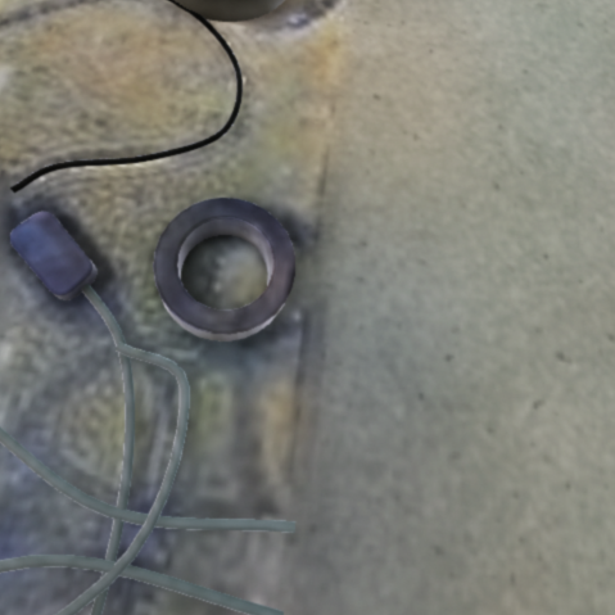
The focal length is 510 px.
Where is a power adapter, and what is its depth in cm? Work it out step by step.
Position in the image: (41, 245)
Endpoints: (25, 221), (81, 288)
Apparent span = sqrt((81 - 25)^2 + (288 - 221)^2) = 87 px
True span ≈ 7.6 cm
Distance from the camera = focal length * true span / apparent span = 510 * 7.6 / 87 = 44.6 cm
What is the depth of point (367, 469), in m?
0.430
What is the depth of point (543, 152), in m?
0.564
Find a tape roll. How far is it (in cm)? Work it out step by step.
Position in the image: (200, 213)
Endpoints: (224, 198), (224, 341)
Apparent span = 341 - 198 = 143 px
True span ≈ 12.3 cm
Distance from the camera = focal length * true span / apparent span = 510 * 12.3 / 143 = 43.9 cm
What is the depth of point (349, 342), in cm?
46.5
